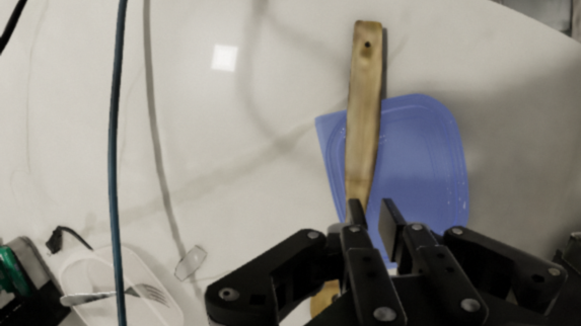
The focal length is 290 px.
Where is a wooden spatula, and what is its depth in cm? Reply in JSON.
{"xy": [363, 135], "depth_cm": 22.8}
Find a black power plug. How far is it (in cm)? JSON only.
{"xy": [54, 240], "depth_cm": 26.4}
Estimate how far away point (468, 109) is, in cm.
24.0
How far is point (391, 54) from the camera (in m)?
0.232
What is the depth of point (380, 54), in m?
0.216
